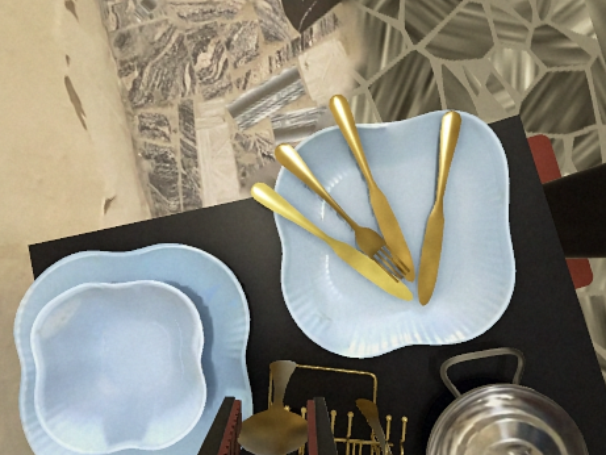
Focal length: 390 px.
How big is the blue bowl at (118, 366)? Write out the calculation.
Real size ≈ 16.2 cm
Opposite edges: (35, 371), (200, 363)
Size in the image = √((200 - 35)² + (371 - 363)²) = 165 px
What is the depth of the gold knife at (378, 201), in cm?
42.1
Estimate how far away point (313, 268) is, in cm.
43.6
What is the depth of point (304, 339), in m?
0.438
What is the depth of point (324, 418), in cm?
15.9
